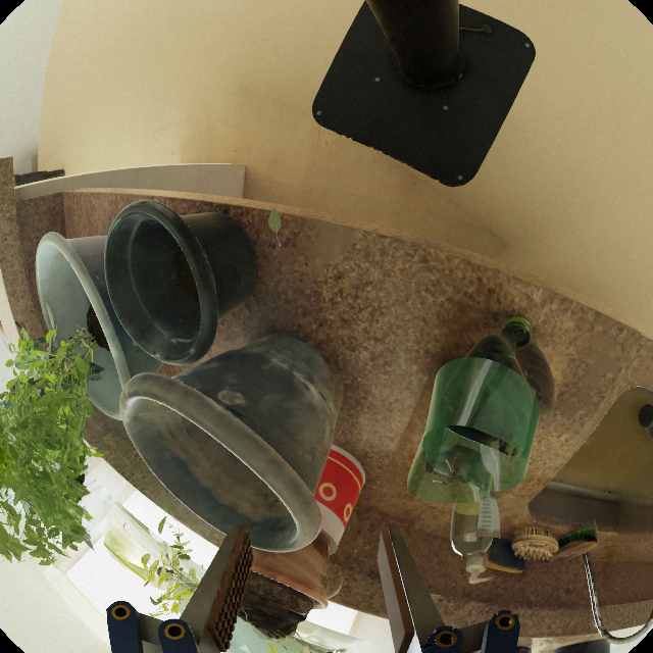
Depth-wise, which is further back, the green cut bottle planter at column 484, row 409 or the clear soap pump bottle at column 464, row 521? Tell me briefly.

the clear soap pump bottle

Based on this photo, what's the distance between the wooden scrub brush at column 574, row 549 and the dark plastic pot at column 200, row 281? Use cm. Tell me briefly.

It comes to 79.3 centimetres.

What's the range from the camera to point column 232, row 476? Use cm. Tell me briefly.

It's 39.6 centimetres away.

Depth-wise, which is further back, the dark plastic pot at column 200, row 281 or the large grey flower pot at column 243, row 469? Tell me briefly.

The large grey flower pot is further.

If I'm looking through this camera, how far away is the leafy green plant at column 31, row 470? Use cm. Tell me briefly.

The depth is 30.5 centimetres.

